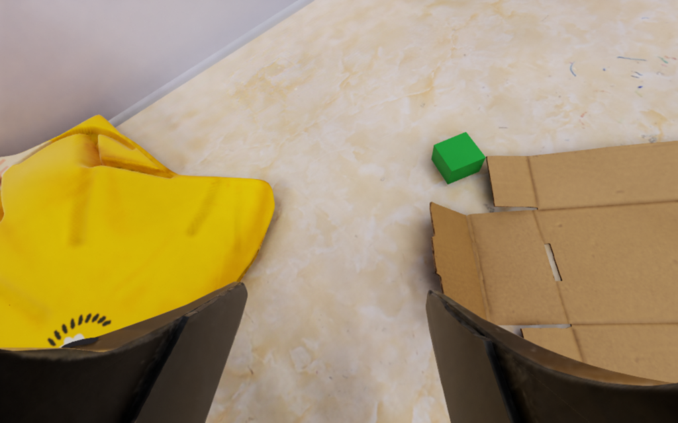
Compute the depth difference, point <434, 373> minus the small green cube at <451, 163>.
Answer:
Approx. -1.7 inches.
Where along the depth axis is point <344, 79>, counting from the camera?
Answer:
Approx. 14.0 inches.
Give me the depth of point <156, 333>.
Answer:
Approx. 3.2 inches.
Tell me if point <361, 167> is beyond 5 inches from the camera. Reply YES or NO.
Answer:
YES.
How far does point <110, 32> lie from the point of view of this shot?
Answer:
Approx. 13.8 inches.
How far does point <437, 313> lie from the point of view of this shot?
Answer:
Approx. 5.1 inches.
